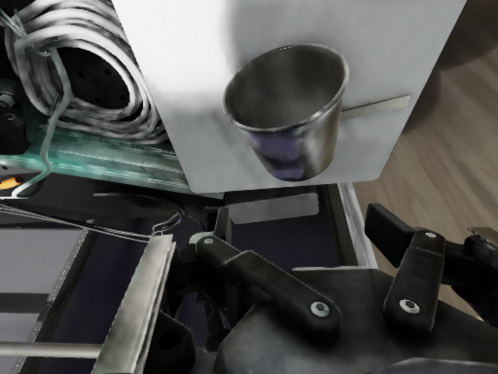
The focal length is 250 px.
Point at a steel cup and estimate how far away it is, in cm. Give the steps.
Position in the image: (302, 84)
Edge pixels: (269, 173), (293, 44)
Span in pixels = sqrt((293 - 269)**2 + (173 - 44)**2) = 131 px
Actual span ~ 8.3 cm
Distance = focal length * actual span / span in pixels = 250 * 8.3 / 131 = 15.8 cm
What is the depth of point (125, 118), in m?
0.253
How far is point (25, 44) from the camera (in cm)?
16.6
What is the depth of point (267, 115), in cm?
18.9
